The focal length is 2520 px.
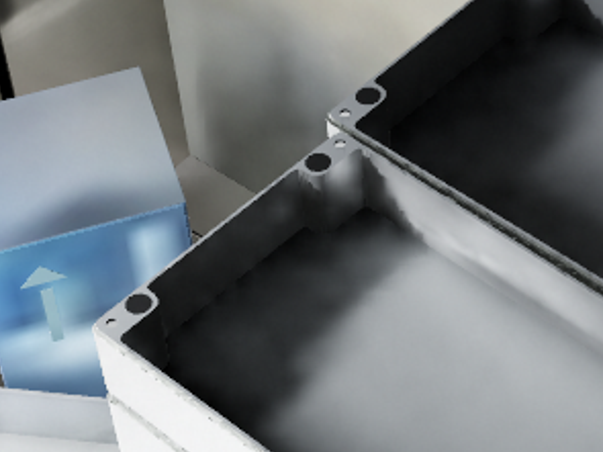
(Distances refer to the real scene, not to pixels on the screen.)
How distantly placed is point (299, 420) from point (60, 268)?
0.36 m

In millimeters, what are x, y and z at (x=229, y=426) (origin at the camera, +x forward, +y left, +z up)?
(1067, 30, -84)

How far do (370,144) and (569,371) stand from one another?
14.5 cm

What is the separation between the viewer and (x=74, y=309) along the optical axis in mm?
1472

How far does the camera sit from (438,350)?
44.77 inches

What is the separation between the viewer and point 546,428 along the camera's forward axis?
3.614 ft

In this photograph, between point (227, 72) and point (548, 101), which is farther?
point (227, 72)

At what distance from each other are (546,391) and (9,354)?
462 mm

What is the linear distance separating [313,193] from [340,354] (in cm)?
8.1

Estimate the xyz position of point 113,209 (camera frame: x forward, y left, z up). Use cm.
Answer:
(143.5, 10.6, 0.9)

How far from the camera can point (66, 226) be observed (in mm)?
1430

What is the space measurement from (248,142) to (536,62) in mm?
487

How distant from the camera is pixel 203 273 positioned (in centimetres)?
115.4

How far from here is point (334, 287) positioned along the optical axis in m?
1.17

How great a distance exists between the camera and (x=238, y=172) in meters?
1.76

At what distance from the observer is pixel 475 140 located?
4.022 ft

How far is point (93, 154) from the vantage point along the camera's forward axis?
57.76 inches

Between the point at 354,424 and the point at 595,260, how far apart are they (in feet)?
0.47

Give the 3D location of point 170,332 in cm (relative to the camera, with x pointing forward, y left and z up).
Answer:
(115.8, 6.0, -4.9)
